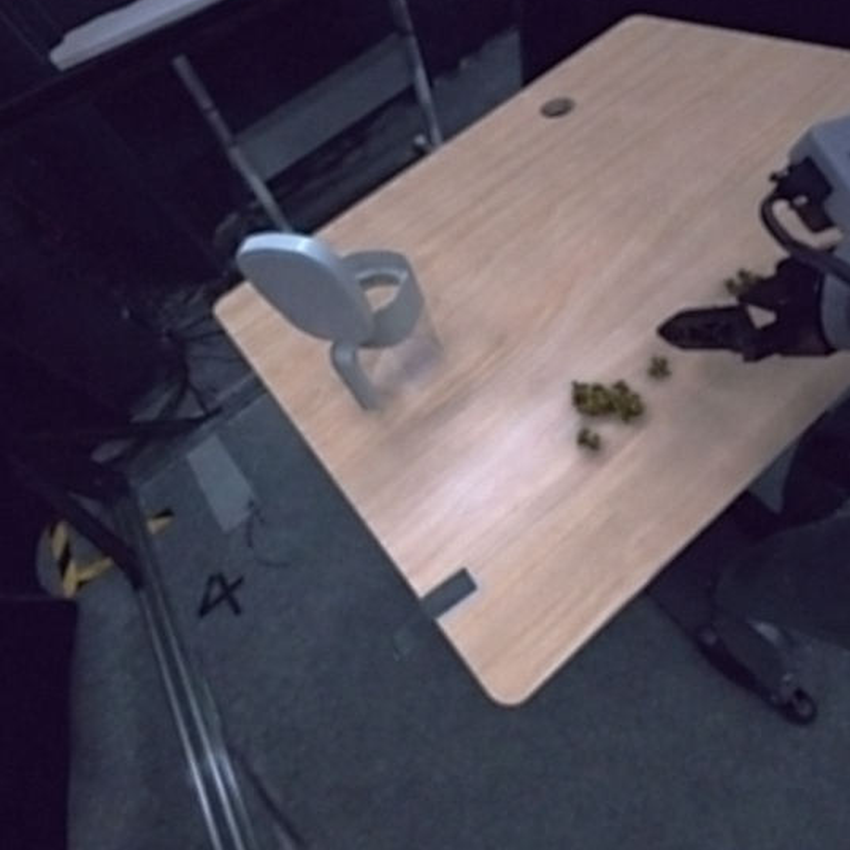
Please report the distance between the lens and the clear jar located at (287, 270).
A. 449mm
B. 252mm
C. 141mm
B. 252mm
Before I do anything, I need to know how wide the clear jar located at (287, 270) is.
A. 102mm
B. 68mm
A. 102mm
